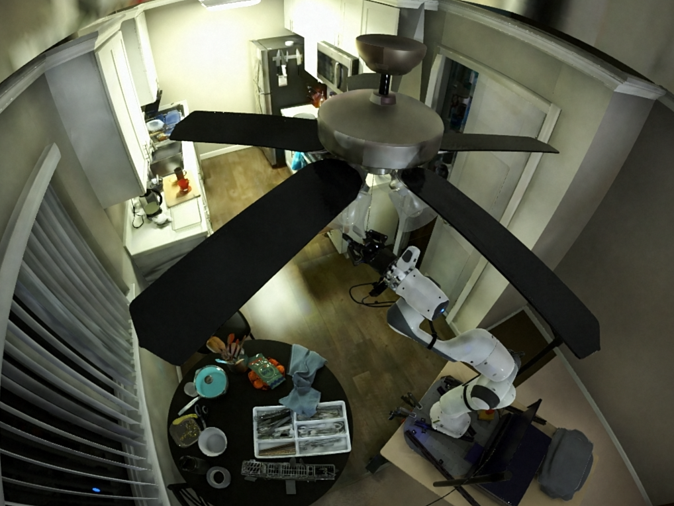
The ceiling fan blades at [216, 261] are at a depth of 0.5 metres.
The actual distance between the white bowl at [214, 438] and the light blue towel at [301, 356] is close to 0.7 metres.
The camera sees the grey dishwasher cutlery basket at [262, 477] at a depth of 1.2 metres.
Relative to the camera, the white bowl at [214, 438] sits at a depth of 1.5 metres.
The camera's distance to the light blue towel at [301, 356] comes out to 1.9 metres.
